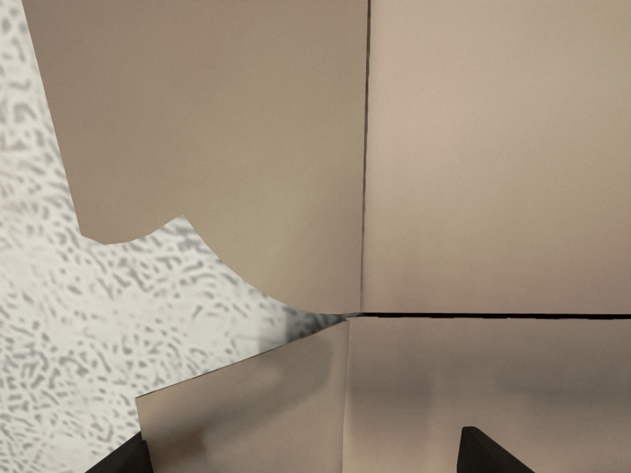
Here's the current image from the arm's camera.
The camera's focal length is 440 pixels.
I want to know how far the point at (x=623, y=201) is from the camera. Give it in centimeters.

roughly 10.0 centimeters

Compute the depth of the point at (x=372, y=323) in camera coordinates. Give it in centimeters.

roughly 11.5 centimeters

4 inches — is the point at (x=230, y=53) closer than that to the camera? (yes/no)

yes

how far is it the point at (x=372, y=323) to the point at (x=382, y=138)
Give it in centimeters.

roughly 4.8 centimeters

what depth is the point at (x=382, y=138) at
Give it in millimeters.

roughly 96 millimeters

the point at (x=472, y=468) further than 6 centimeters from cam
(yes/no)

yes

